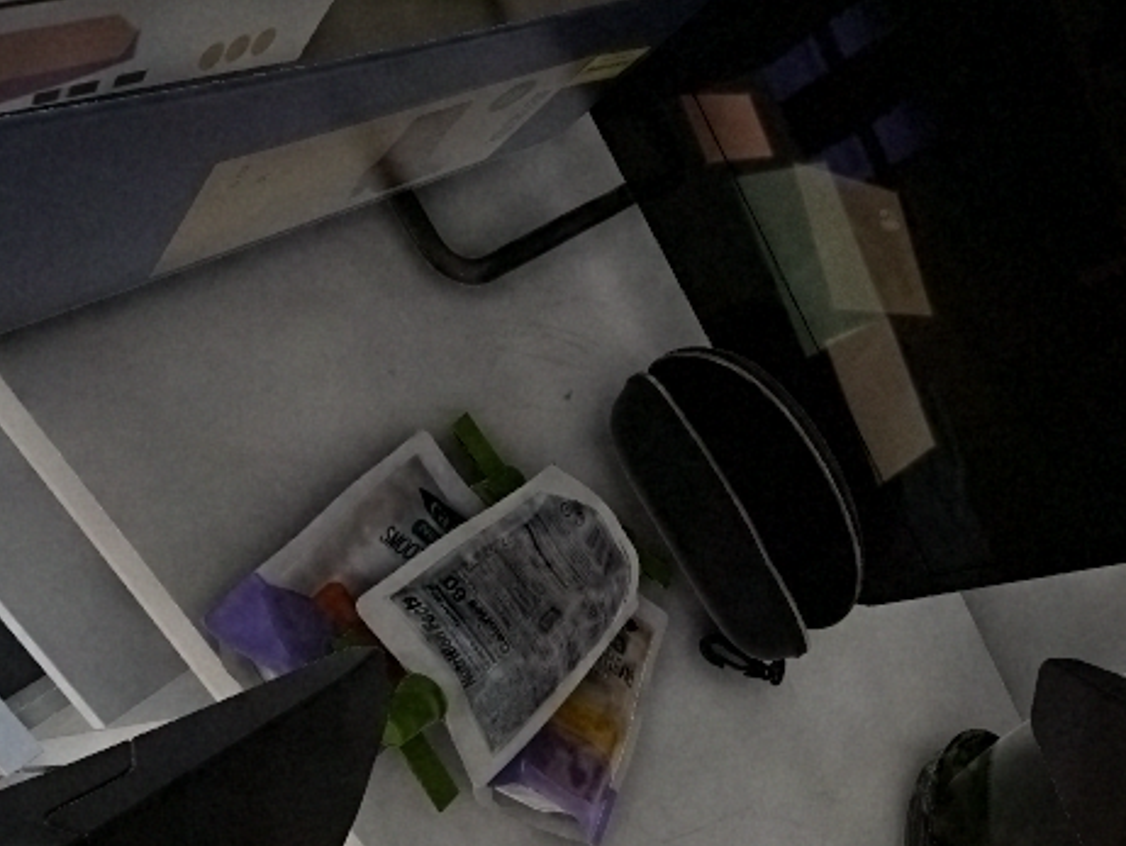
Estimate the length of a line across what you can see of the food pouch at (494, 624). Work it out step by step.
Actual size: about 7.8 cm
Endpoints: (434, 542), (557, 709)
Size in pixels = sqrt((557 - 434)^2 + (709 - 542)^2) = 207 px
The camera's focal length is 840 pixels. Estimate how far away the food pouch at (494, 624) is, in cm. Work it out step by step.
Depth = focal length * actual size / size in pixels = 840 * 7.8 / 207 = 31.7 cm
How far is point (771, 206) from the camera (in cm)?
36.7
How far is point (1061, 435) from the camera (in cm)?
35.6
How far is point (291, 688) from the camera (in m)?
0.091
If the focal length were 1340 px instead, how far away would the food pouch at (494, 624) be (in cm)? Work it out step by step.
Depth = focal length * actual size / size in pixels = 1340 * 7.8 / 207 = 50.5 cm
